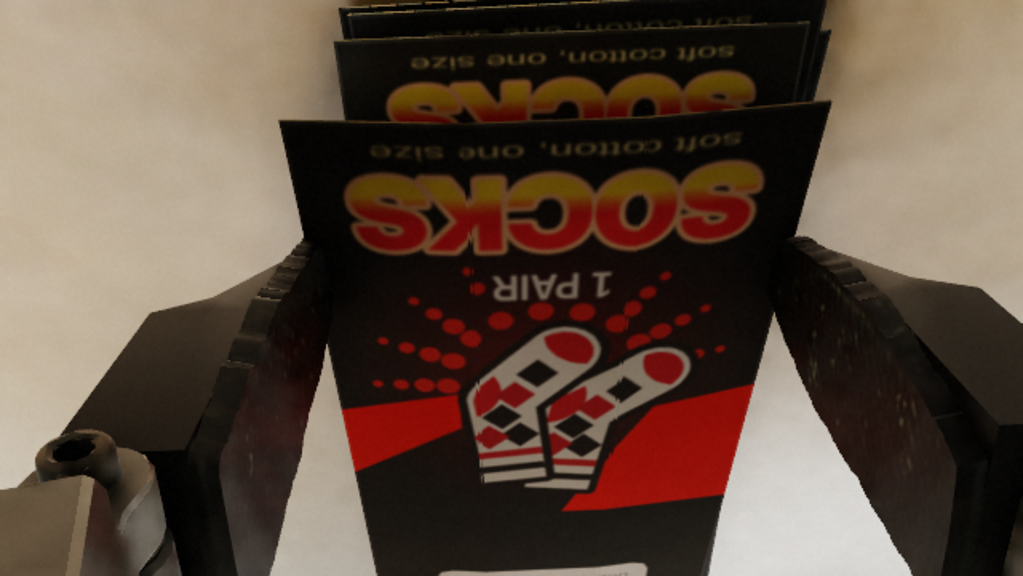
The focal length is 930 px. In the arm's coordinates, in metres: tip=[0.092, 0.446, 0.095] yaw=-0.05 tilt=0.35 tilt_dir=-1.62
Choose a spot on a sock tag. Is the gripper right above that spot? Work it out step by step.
Sock tag: at (809, 93)
Going straight down, the gripper lands at: (543, 206)
Gap right in the picture ≈ 0.040 m
Gap up in the picture ≈ 0.016 m
Picture right, in the arm's axes = (cos(yaw), sin(yaw)) = (cos(-0.05), sin(-0.05)) = (0.999, -0.050)
Picture up, in the arm's axes = (-sin(yaw), cos(yaw)) = (0.050, 0.999)
Move = gap right × picture right + gap up × picture up = 0.040 × (0.999, -0.050) + 0.016 × (0.050, 0.999) = (0.041, 0.014) m
Target = tip + move = (0.092, 0.446) + (0.041, 0.014) = (0.133, 0.460) m
Distance to move = √(0.041² + 0.014²) = 0.043 m
Lined up (within 0.02 m)? 0.043 ≥ 0.02, so no
